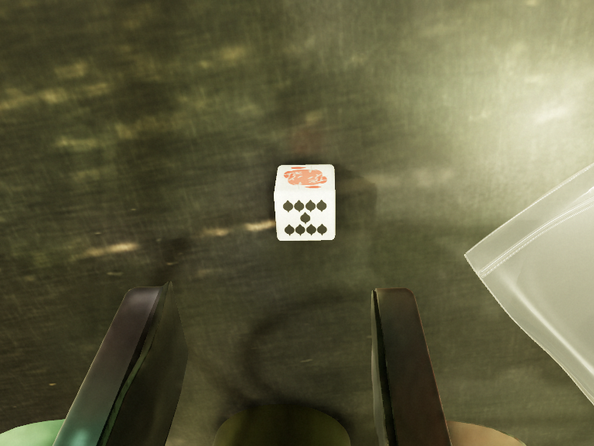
### Depth ordering question: pixel (312, 6) in front of pixel (69, 371) relative to the camera? Return a boolean.
True

### Say the depth of pixel (188, 214). Use cm. Round it. Leave out the unit.
16

### Estimate the distance between the camera and the white die seen at (297, 208). Use cm. Round it. Leave out the unit.
14

### Estimate the distance between the camera and pixel (445, 210). Use cm. Round it. Leave out the unit.
15

### Taking depth into account, what's the distance between pixel (436, 420) and pixel (23, 89) in cm? Round it. Leave out the unit.
13

### From this vantage point, how far off is pixel (377, 104) in cm? Round it. Leave out the unit.
14

